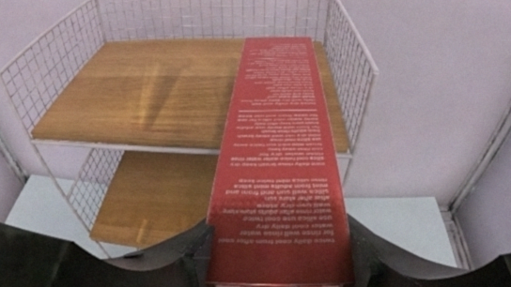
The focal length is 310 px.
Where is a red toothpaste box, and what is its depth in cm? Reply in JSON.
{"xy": [253, 257], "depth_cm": 10.1}
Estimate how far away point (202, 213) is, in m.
0.38
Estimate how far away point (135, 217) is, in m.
0.37
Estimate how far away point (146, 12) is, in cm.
42.9
